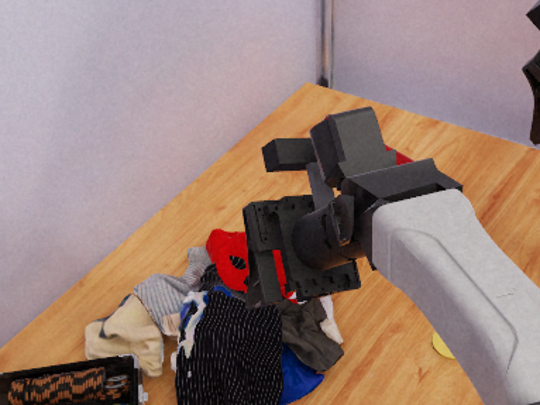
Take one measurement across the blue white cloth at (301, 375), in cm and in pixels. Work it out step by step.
Actual size ≈ 5.2 cm
Opposite edges: (283, 374), (324, 377)
Size in pixels = √((324 - 283)² + (377 - 374)²) = 41 px
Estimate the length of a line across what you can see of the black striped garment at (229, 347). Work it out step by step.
Actual size ≈ 11.7 cm
Opposite edges: (193, 336), (281, 364)
Size in pixels = √((281 - 193)² + (364 - 336)²) = 92 px
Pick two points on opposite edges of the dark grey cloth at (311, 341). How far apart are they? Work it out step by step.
Actual size ≈ 9.8 cm
Opposite edges: (294, 303), (324, 370)
Size in pixels = √((324 - 294)² + (370 - 303)²) = 73 px
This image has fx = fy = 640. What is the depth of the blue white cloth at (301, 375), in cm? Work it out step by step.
Distance from the camera = focal length · actual size / size in pixels = 640 · 5.2 / 41 = 81.2 cm
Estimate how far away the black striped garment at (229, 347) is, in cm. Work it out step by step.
Distance from the camera = focal length · actual size / size in pixels = 640 · 11.7 / 92 = 81.4 cm
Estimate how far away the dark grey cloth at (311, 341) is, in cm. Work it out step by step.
Distance from the camera = focal length · actual size / size in pixels = 640 · 9.8 / 73 = 85.9 cm
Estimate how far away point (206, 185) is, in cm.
111.9
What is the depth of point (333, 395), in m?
0.795
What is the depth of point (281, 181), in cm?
109.9
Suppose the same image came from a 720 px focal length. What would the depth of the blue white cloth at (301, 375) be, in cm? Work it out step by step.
Distance from the camera = focal length · actual size / size in pixels = 720 · 5.2 / 41 = 91.3 cm
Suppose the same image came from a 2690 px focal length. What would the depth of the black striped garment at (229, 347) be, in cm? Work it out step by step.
Distance from the camera = focal length · actual size / size in pixels = 2690 · 11.7 / 92 = 342.1 cm
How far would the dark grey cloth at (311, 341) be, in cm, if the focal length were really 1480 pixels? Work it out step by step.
Distance from the camera = focal length · actual size / size in pixels = 1480 · 9.8 / 73 = 198.7 cm
